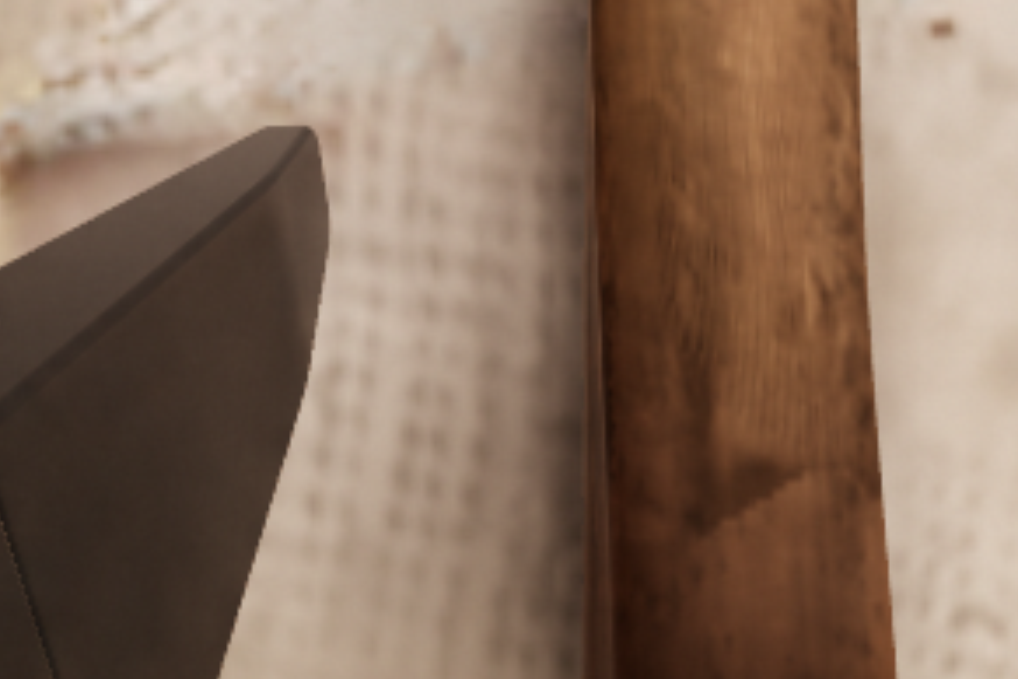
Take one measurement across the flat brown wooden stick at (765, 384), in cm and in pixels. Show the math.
Physical span ≈ 3.5 cm
Opposite edges: (585, 396), (874, 378)
Span in the image = √((874 − 585)² + (396 − 378)²) = 290 px
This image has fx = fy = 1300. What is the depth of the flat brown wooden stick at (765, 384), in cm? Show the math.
Distance = focal length × physical span ÷ span in the image = 1300 × 3.5 ÷ 290 = 15.7 cm
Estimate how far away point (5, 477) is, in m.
0.060
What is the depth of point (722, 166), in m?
0.155
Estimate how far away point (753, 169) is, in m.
0.155
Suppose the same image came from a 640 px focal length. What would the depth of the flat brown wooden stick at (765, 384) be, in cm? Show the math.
Distance = focal length × physical span ÷ span in the image = 640 × 3.5 ÷ 290 = 7.7 cm
